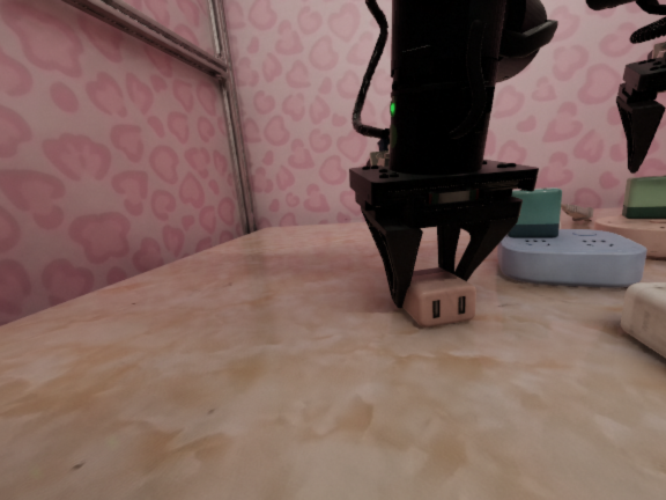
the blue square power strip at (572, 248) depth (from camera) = 23.3 centimetres
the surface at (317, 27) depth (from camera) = 66.7 centimetres
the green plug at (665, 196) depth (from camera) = 30.6 centimetres
